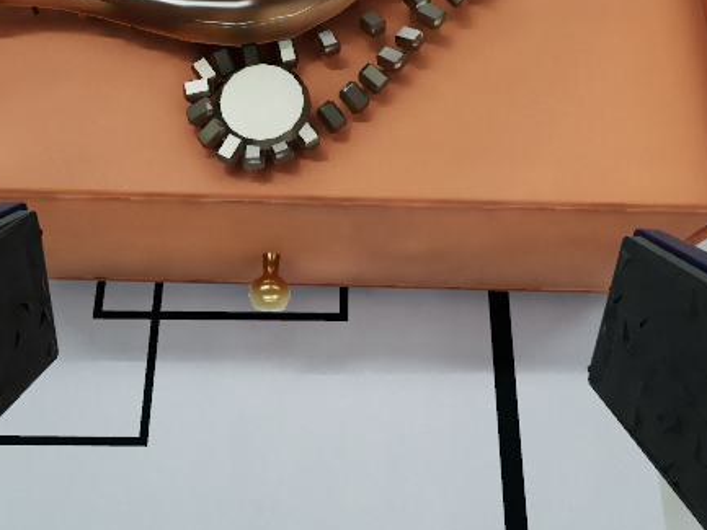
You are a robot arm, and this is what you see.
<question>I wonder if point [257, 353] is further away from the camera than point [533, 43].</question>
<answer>yes</answer>
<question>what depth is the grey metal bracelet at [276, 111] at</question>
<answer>5.9 inches</answer>
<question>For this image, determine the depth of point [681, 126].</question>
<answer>6.5 inches</answer>
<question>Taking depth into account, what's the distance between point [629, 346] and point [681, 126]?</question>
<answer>4.3 inches</answer>
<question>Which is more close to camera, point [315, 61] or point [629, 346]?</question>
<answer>point [629, 346]</answer>
